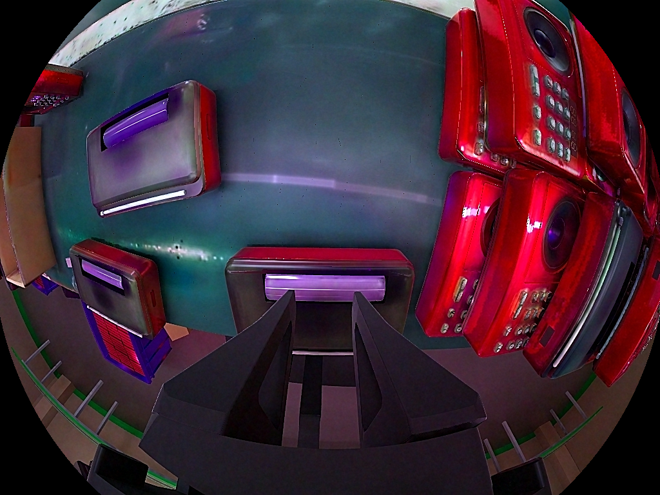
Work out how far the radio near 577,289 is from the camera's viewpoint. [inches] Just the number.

2.9

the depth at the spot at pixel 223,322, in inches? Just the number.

6.9

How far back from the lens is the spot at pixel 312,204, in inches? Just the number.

5.7

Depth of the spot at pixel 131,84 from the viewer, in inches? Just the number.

4.2

